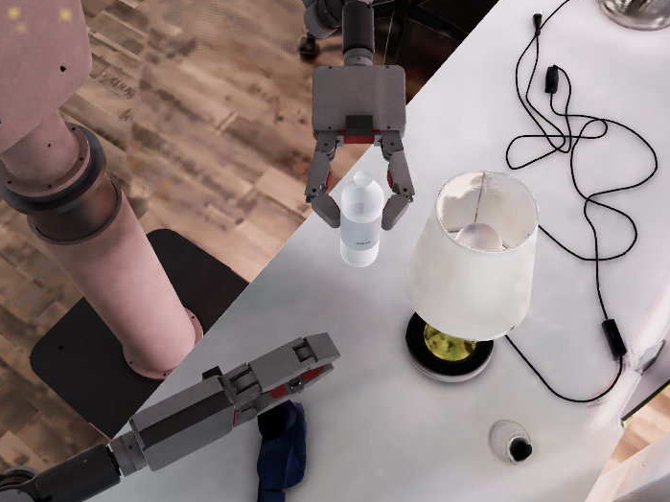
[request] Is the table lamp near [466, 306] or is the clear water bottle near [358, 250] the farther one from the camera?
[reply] the clear water bottle
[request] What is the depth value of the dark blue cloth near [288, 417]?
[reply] 978 mm
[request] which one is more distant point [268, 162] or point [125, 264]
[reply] point [268, 162]
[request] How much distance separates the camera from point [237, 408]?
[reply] 817 mm
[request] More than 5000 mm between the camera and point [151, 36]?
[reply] nope
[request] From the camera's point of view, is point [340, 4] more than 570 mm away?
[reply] yep
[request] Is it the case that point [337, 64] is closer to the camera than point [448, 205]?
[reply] nope
